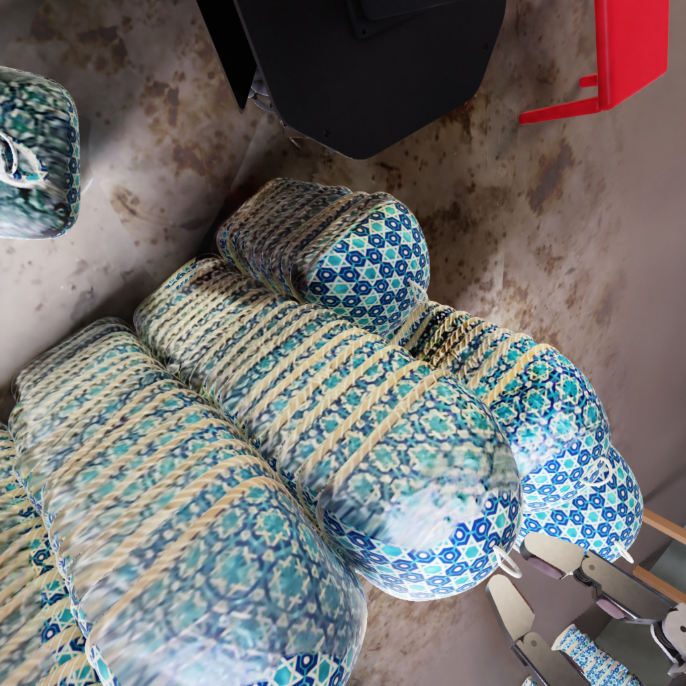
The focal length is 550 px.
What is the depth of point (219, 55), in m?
0.84
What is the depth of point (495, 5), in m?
0.98
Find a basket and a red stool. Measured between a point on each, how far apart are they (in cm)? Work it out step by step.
Basket: at (436, 476), depth ≈ 51.5 cm
Red stool: at (632, 29), depth ≈ 123.2 cm
Offset in the image plane ≈ 100.7 cm
Depth offset = 123.2 - 51.5 = 71.7 cm
Distance = √(offset in the image plane² + depth offset²) = √(100.7² + 71.7²) = 123.6 cm
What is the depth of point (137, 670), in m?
0.43
